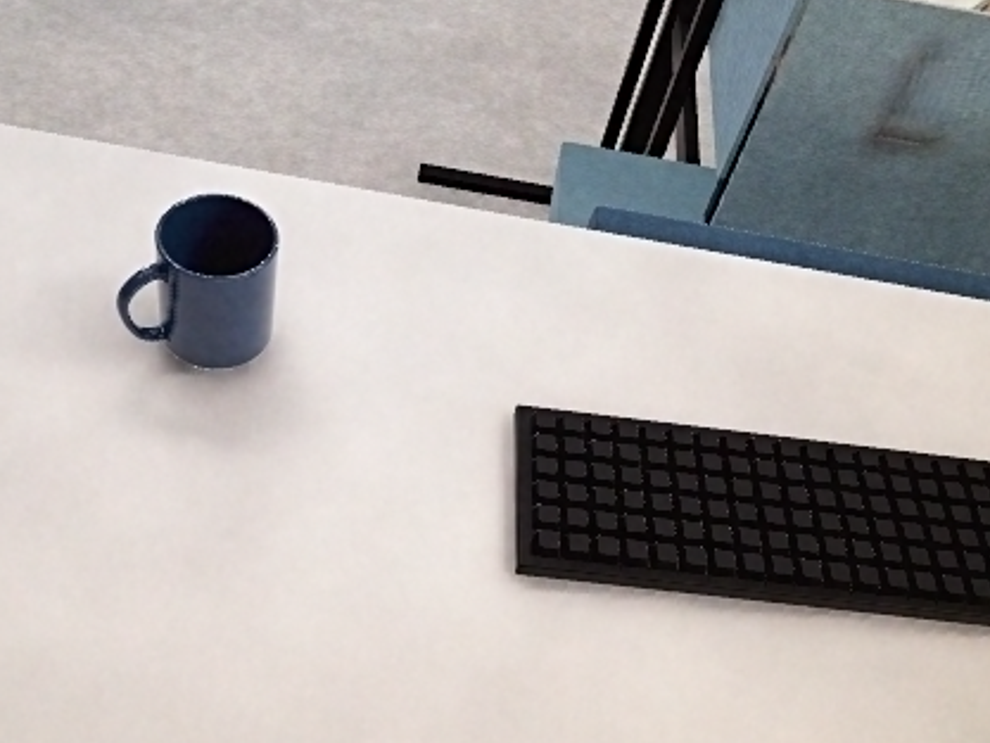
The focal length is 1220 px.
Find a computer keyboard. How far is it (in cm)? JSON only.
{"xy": [718, 516], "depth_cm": 79.7}
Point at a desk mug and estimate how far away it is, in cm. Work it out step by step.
Pixel: (202, 238)
Edges: (174, 355), (251, 202)
Size in the image = √((251 − 174)² + (355 − 202)²) = 171 px
Physical size ≈ 11.7 cm
Depth = focal length × physical size ÷ size in the image = 1220 × 11.7 ÷ 171 = 83.5 cm
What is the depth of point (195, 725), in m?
0.69
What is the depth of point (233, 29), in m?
2.26
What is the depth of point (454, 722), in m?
0.71
